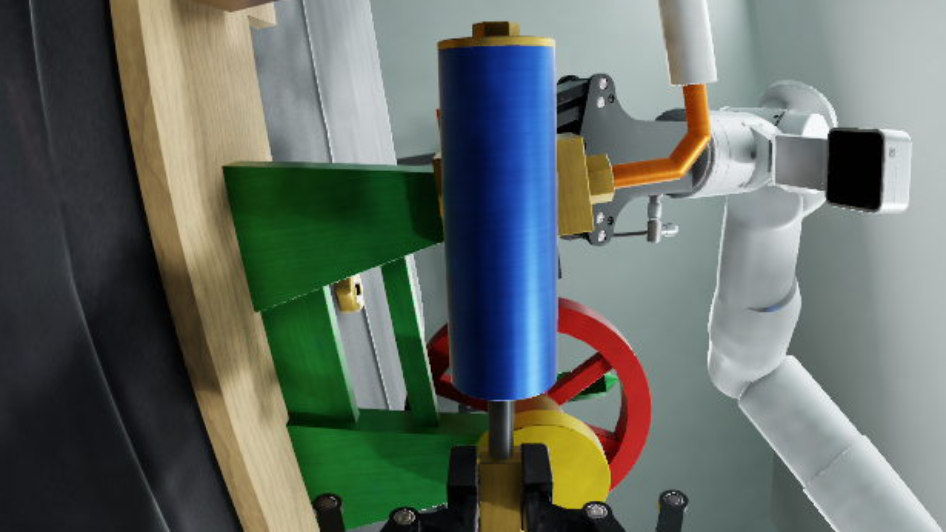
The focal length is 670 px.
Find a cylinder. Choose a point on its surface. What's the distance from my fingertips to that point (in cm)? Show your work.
Where the fingertips would meet: at (499, 468), depth ≈ 18.2 cm
Cylinder: at (514, 242), depth ≈ 15.1 cm
Ahead = object depth - fingertip depth = 15.1 - 18.2 = -3.1 cm
Right of the fingertips ≈ 0.3 cm
Down from the fingertips ≈ -6.3 cm
Distance = √(ahead² + right² + down²) = √((-3.1)² + 0.3² + (-6.3)²) = 7.0 cm
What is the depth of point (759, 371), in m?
0.65
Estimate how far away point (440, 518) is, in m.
0.16
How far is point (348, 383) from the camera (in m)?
0.23
